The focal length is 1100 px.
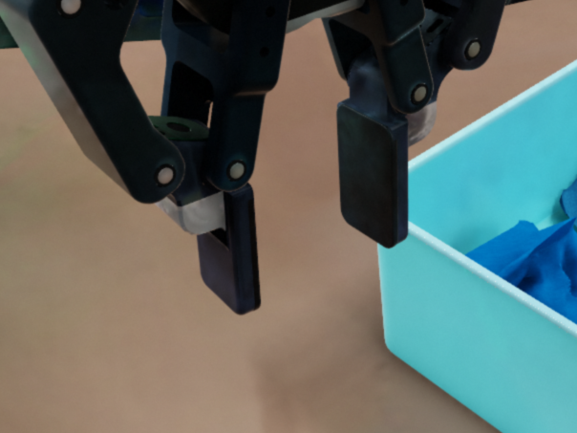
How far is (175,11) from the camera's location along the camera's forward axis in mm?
256

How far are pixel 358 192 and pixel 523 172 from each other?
332 mm

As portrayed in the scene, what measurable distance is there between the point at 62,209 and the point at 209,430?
201 millimetres

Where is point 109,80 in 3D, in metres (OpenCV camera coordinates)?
(-0.036, -0.028, 0.223)

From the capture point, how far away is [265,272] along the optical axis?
632 millimetres

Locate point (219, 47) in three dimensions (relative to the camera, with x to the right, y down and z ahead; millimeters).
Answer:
(-15, -38, 246)

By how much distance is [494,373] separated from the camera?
1.704 ft

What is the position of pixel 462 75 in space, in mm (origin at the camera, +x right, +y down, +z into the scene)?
(124, -101, 792)

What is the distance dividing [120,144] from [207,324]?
37.6 centimetres

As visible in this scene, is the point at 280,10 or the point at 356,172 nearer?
the point at 280,10

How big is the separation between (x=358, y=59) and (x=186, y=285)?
0.351m

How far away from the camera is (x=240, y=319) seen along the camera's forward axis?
60.3 cm

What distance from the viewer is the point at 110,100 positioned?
225 mm

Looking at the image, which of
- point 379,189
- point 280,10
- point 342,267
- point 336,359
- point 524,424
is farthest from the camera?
point 342,267

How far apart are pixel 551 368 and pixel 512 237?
9.3 cm

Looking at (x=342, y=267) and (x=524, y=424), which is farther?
(x=342, y=267)

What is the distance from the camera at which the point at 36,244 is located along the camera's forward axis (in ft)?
2.140

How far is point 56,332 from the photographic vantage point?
1.954 ft

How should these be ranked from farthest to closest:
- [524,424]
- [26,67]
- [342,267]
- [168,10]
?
1. [26,67]
2. [342,267]
3. [524,424]
4. [168,10]

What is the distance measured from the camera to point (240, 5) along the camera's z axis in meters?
0.233

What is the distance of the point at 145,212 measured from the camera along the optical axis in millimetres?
675

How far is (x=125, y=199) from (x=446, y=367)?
0.791 feet

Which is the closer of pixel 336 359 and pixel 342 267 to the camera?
pixel 336 359
